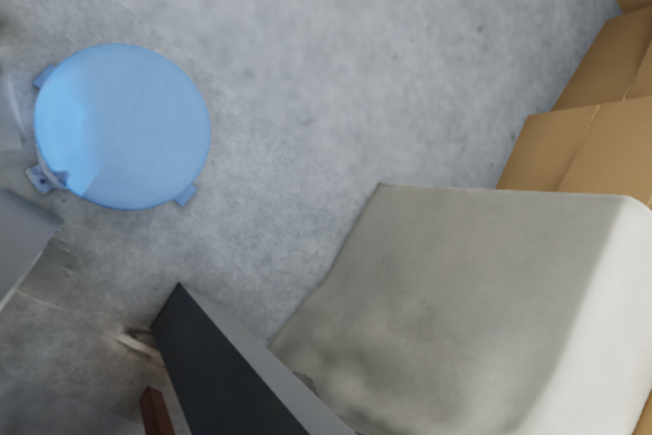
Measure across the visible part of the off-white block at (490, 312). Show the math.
Real size ≈ 85.6 cm
Opposite edges: (354, 223), (641, 412)
Size in pixels = √((641 − 354)² + (412 − 223)²) = 344 px
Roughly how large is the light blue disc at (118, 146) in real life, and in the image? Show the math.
Real size ≈ 32.0 cm
Opposite edges: (114, 209), (126, 43)
Size in pixels = √((126 − 114)² + (209 − 43)²) = 166 px
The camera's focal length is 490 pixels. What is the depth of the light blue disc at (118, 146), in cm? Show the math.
Distance from the camera = focal length × real size ÷ size in pixels = 490 × 32.0 ÷ 166 = 94.5 cm
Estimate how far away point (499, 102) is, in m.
1.80
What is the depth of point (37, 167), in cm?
115.9
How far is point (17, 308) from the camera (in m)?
1.18
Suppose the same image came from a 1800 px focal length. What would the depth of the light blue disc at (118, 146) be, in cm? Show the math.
Distance from the camera = focal length × real size ÷ size in pixels = 1800 × 32.0 ÷ 166 = 347.0 cm
